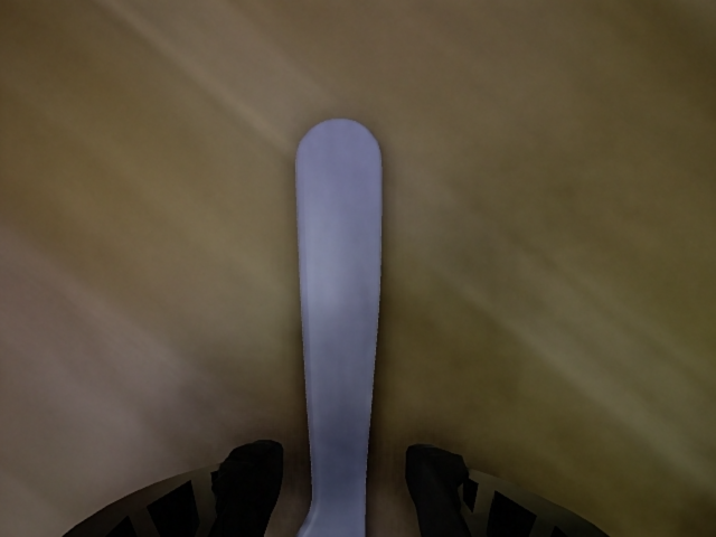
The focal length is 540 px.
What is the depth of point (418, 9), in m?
0.130
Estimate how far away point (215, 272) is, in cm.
12.5
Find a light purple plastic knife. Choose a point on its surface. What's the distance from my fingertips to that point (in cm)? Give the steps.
Where the fingertips would meet: pixel (333, 482), depth ≈ 11.5 cm
Light purple plastic knife: pixel (341, 318), depth ≈ 12.2 cm
Forward = object depth − fingertip depth = 12.2 − 11.5 = 0.7 cm
Right of the fingertips ≈ 0.1 cm
Down from the fingertips ≈ -3.4 cm
Distance = √(forward² + right² + down²) = √(0.7² + 0.1² + (-3.4)²) = 3.5 cm
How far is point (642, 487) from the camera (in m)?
0.126
